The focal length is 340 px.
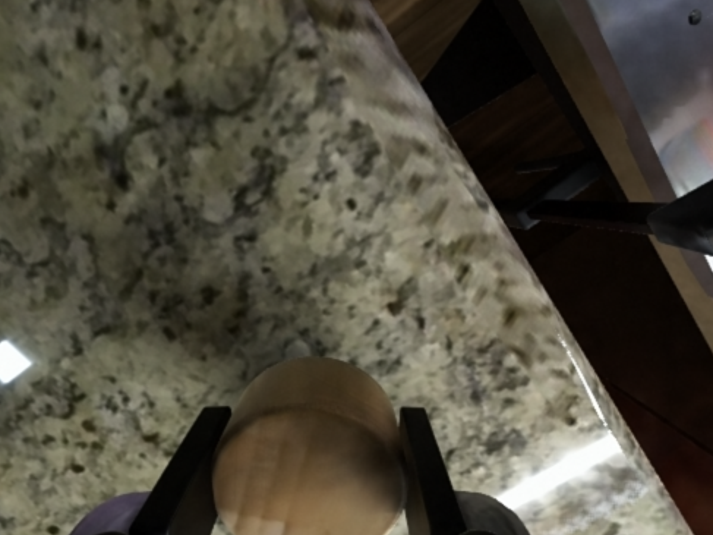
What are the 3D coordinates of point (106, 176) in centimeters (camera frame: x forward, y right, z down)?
(10.1, -7.8, -2.7)

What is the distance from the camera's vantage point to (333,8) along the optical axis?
97 mm

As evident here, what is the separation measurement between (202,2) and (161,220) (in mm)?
62

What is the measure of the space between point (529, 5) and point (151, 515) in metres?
0.225

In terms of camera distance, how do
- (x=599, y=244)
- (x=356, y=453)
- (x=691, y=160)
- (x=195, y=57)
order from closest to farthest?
(x=356, y=453) → (x=195, y=57) → (x=691, y=160) → (x=599, y=244)

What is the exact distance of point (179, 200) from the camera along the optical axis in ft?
0.341

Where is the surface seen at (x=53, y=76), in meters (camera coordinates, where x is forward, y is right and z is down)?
(0.095, -0.088, -0.054)

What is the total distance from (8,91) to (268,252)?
0.285 ft

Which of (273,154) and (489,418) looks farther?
(489,418)

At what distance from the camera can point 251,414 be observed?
7.5 centimetres

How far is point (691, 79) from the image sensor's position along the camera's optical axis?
0.494 ft

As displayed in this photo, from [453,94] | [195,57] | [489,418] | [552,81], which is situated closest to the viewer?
[195,57]

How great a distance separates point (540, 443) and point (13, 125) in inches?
8.16

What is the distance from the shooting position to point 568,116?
0.209m

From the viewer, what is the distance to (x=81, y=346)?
0.363ft

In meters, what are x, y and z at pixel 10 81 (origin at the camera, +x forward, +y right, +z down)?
(0.094, -0.101, -0.053)

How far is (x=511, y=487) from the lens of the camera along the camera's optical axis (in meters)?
0.134

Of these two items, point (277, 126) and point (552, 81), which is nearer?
point (277, 126)

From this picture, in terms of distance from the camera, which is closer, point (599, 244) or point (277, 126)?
point (277, 126)

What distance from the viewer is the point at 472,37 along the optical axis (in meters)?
0.287

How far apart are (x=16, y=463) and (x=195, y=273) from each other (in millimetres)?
106

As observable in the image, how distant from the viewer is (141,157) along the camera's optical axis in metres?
0.101

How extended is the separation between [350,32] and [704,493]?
53.3cm
